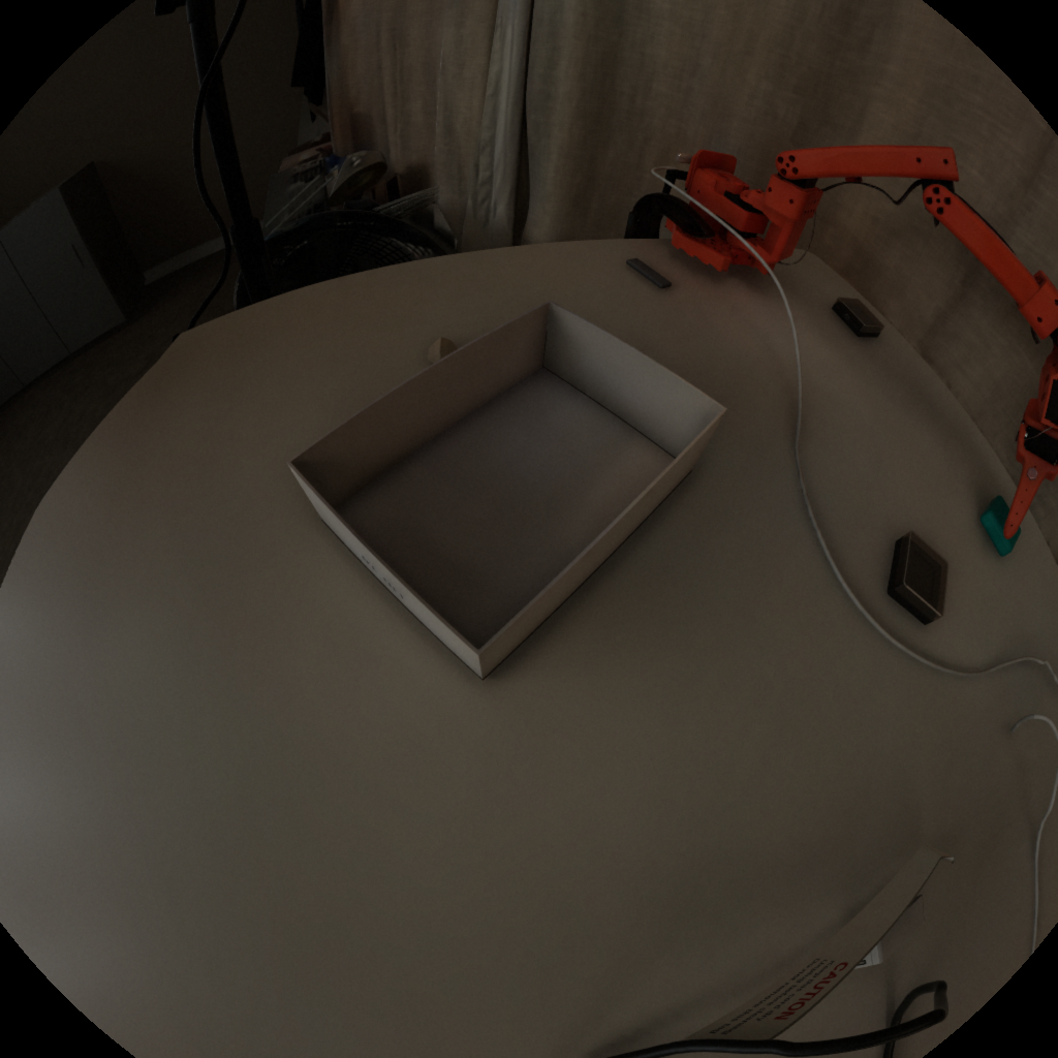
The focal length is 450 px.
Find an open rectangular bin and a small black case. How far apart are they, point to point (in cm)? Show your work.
Open rectangular bin: pixel (510, 418), depth ≈ 24.8 cm
Small black case: pixel (923, 588), depth ≈ 19.7 cm
Difference across the image ≈ 26.3 cm
Depth difference = 24.8 - 19.7 = 5.1 cm
Straight-line distance = √(difference across the image² + depth difference²) = √(26.3² + 5.1²) = 26.8 cm
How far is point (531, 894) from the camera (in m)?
0.143
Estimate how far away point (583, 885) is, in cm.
14.5
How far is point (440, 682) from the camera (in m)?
0.183
